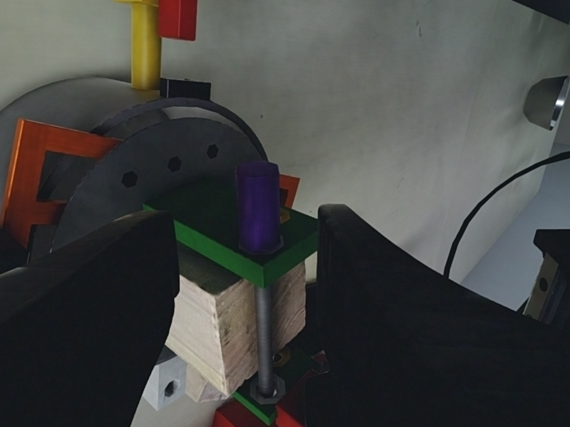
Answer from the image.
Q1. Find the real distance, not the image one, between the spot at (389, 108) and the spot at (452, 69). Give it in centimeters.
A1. 19.4

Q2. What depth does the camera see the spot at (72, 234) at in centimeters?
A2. 13.9

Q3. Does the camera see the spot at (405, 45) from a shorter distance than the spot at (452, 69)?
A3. Yep.

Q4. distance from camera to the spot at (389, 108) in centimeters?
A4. 47.2

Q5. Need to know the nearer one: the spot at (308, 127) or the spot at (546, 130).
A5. spot at (308, 127)

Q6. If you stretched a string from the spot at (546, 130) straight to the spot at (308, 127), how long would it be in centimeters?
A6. 156.8

